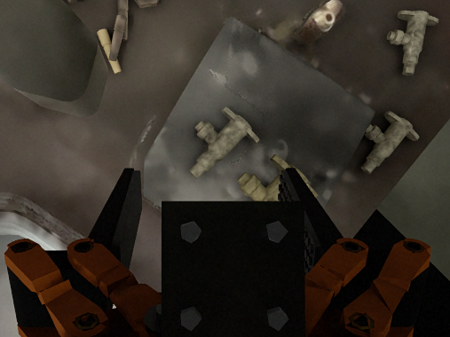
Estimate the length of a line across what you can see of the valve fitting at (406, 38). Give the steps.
Actual size ≈ 2.8 cm
Edges: (389, 31), (422, 46)
Apparent size = √((422 − 389)² + (46 − 31)²) = 36 px
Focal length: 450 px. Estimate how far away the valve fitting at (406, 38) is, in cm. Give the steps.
Depth = focal length × actual size ÷ apparent size = 450 × 2.8 ÷ 36 = 35.0 cm
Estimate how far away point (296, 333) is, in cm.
8.5
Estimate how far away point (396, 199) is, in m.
1.200
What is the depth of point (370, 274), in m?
0.137
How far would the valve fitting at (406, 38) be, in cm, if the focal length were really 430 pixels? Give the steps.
Depth = focal length × actual size ÷ apparent size = 430 × 2.8 ÷ 36 = 33.4 cm
